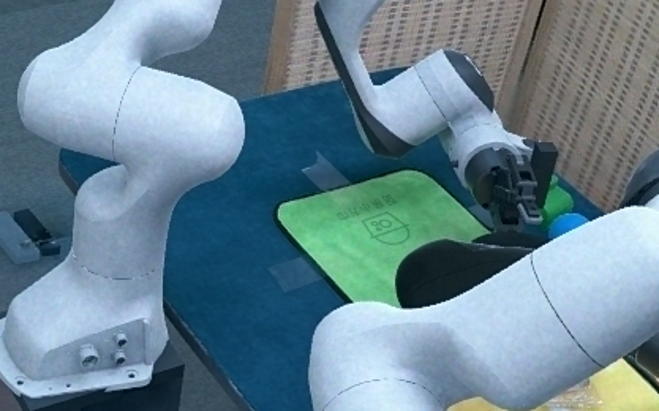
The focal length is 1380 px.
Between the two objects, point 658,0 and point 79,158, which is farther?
point 658,0

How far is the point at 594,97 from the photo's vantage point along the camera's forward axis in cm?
251.3

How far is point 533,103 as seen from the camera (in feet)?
8.630

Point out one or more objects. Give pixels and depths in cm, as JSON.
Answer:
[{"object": "black adapter", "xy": [26, 225], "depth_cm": 299.1}]

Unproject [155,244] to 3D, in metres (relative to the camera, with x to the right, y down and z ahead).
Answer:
(-0.200, 0.045, 1.582)

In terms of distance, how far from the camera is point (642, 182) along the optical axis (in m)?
1.161

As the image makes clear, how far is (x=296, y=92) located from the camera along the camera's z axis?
88.74 inches

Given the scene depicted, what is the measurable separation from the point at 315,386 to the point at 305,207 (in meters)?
0.807

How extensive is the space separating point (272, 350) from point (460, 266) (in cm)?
31.3

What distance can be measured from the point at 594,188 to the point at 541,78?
228 millimetres

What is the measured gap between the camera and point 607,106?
2.497 m

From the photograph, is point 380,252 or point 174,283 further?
point 380,252

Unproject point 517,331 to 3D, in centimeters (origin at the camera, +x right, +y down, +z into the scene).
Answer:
(14.9, 10.0, 110.3)

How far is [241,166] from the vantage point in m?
2.065

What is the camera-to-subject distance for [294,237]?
194.5 cm

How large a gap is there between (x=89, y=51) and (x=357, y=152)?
734 mm

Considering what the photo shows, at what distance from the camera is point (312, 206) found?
6.595 ft
